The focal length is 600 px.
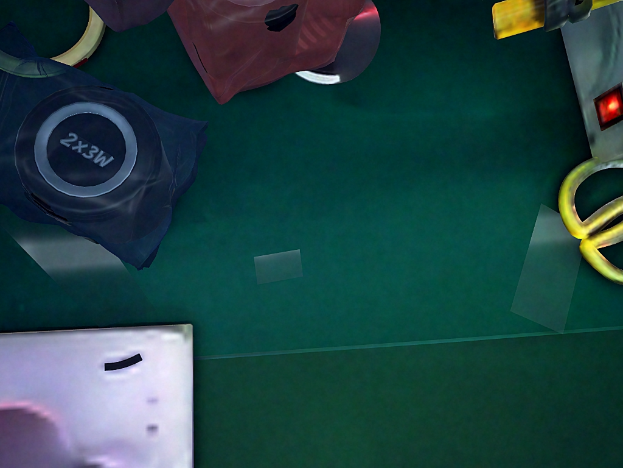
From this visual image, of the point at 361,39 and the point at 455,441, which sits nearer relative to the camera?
the point at 455,441

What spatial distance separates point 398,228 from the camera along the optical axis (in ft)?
1.49

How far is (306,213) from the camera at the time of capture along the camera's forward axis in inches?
17.55

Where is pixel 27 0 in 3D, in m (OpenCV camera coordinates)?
(-0.209, -0.172, 0.442)

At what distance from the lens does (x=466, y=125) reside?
0.47 metres

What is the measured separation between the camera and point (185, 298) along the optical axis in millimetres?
424

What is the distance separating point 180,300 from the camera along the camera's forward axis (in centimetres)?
42.3

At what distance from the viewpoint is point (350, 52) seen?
1.542 ft

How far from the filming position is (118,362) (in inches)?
15.93

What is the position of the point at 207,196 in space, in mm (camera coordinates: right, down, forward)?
(-76, -27, 437)

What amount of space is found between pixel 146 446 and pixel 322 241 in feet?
0.61

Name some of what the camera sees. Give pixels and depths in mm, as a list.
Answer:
- yellow scissors [605,212]: 469 mm

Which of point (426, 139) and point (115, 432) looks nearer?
point (115, 432)

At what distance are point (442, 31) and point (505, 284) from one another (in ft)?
0.69

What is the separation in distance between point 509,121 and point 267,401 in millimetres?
287

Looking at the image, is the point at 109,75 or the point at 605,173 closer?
the point at 109,75

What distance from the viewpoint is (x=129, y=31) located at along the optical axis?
0.45 meters

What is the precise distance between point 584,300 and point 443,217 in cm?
12.8
